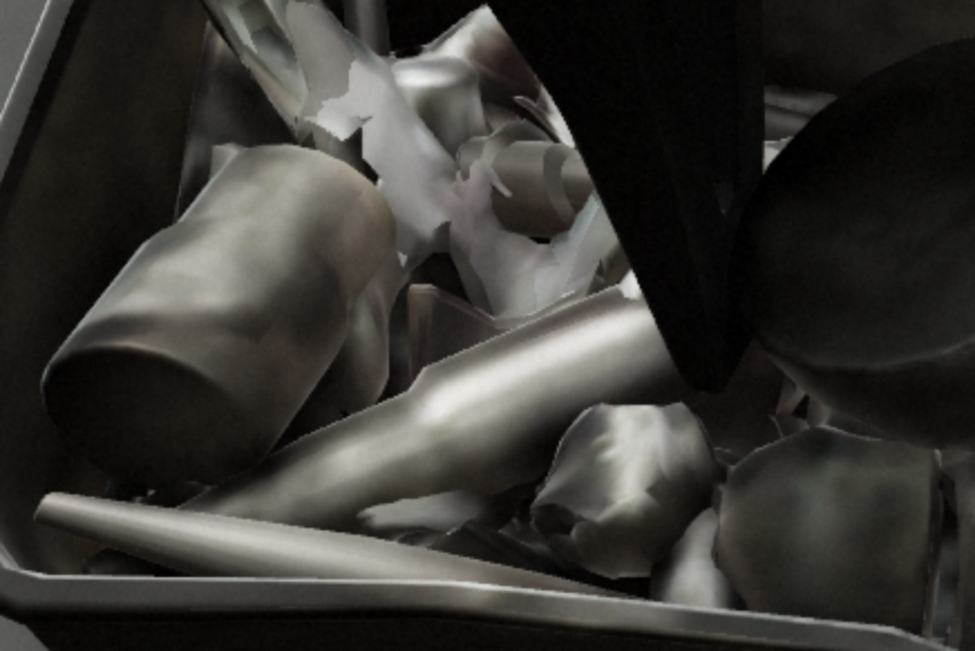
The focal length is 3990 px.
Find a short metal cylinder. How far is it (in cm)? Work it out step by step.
Pixel: (238, 300)
Edge pixels: (107, 474), (348, 163)
Size in the image = √((348 - 107)² + (474 - 163)²) = 393 px
Actual size ≈ 3.9 cm
Depth = focal length × actual size / size in the image = 3990 × 3.9 / 393 = 39.6 cm
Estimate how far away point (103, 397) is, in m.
0.368
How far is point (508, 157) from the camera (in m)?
0.402
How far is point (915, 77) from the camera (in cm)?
34.6
